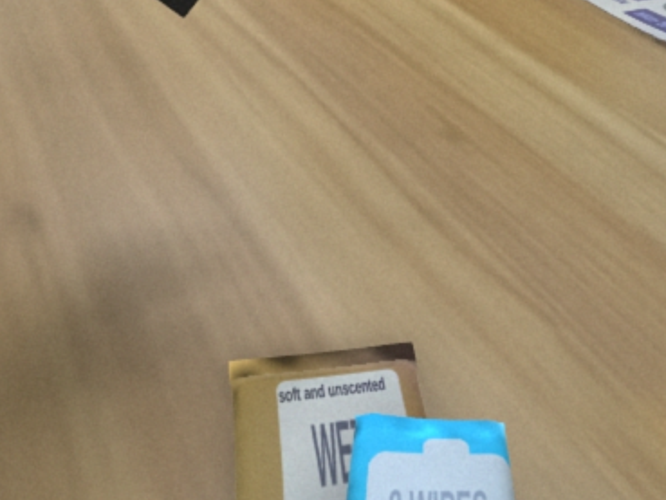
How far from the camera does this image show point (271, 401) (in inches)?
9.34

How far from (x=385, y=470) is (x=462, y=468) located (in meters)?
0.02

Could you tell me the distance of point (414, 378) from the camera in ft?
0.81

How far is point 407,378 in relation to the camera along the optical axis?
0.24 m

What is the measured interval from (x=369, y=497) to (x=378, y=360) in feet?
0.32

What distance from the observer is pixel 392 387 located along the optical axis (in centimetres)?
23.9

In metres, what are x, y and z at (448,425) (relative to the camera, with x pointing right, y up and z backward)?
(0.034, -0.051, -0.183)

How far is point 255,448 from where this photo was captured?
0.736 feet

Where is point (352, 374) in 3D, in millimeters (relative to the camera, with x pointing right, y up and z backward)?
(8, -48, -244)

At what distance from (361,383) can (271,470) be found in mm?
45

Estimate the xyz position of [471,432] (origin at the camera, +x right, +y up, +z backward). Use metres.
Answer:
(0.040, -0.053, -0.180)

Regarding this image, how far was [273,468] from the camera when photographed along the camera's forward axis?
0.22 m

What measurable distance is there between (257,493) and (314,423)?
0.100ft

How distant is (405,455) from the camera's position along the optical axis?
176 mm

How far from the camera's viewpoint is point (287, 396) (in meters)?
0.24

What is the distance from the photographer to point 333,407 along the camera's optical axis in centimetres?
23.3
